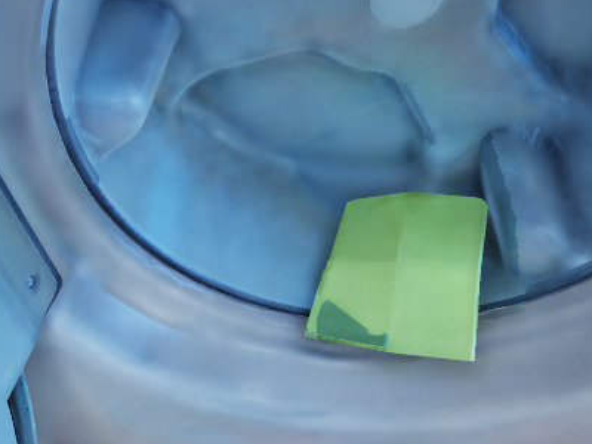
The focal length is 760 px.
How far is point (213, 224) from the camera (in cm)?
32.9
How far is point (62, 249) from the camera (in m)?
0.274
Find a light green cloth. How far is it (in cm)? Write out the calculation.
Position in the image: (387, 241)
Endpoints: (389, 351), (404, 192)
Apparent size = sqrt((404 - 389)^2 + (351 - 192)^2) = 160 px
Actual size ≈ 7.0 cm
Depth = focal length * actual size / apparent size = 760 * 7.0 / 160 = 33.2 cm
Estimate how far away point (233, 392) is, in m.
0.315
